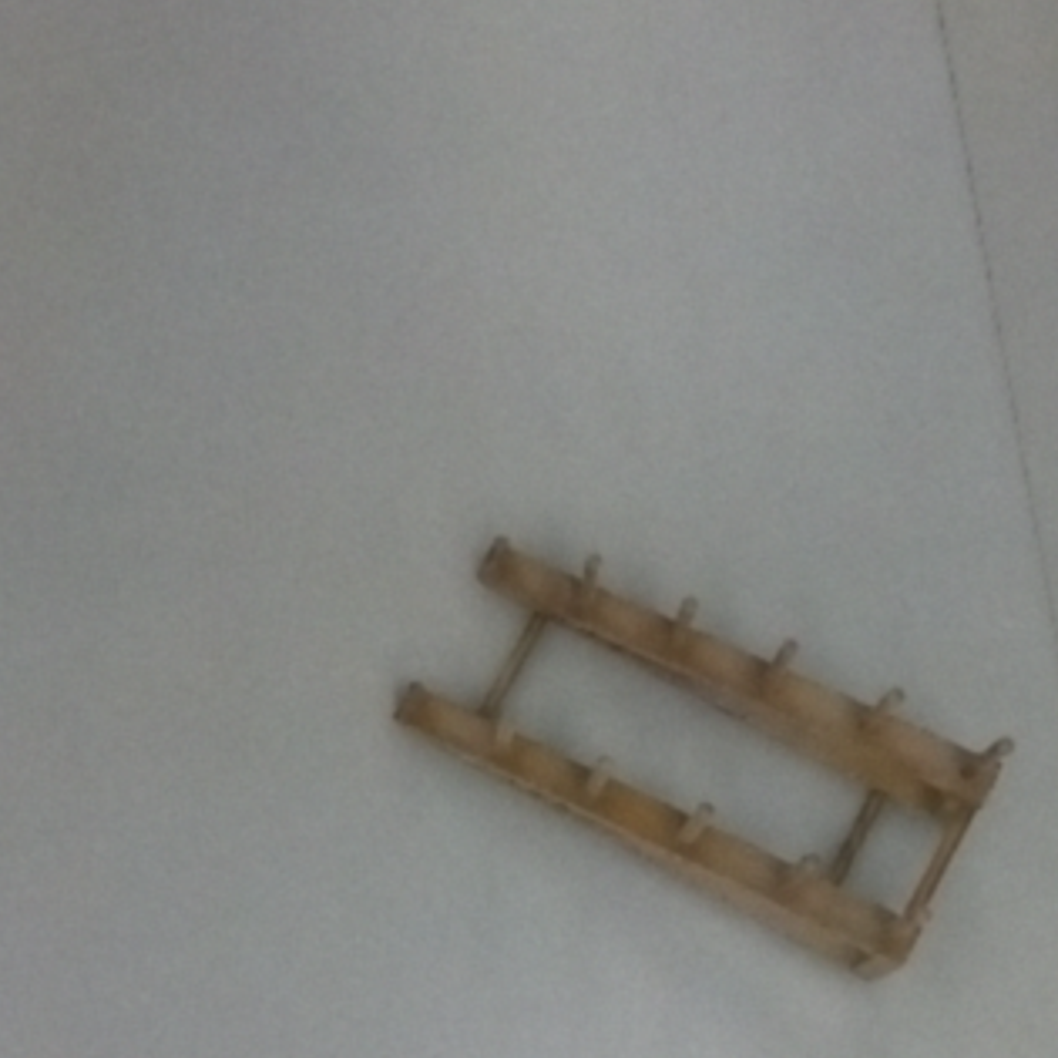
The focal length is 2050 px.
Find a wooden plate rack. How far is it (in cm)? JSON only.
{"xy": [864, 928], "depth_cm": 106.4}
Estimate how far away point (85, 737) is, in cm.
119.1
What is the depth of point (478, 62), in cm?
129.8
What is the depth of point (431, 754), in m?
1.185
